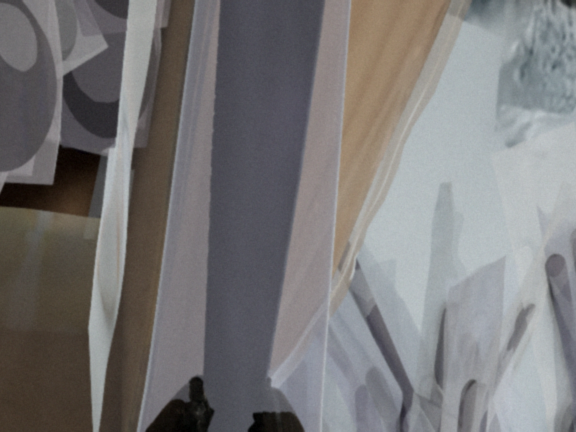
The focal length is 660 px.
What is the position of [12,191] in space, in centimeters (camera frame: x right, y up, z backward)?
(-11.7, 1.0, -28.1)

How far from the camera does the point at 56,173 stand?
28.2 cm

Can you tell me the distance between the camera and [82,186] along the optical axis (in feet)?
0.94

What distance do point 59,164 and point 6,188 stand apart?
0.02 m

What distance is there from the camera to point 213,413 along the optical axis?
81 millimetres

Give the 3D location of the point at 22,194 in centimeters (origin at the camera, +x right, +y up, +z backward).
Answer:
(-11.3, 0.9, -28.2)

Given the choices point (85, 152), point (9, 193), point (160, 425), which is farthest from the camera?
point (9, 193)

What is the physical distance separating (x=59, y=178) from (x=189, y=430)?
0.23 meters

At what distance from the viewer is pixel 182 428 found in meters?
0.07

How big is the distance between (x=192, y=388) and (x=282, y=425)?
0.01m

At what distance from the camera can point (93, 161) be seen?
28.3cm

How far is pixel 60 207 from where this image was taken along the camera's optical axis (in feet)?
0.94

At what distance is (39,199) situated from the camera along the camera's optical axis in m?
0.28

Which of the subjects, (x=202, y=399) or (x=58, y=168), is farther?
(x=58, y=168)

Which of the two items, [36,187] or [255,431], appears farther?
[36,187]

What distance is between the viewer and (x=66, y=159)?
11.04 inches
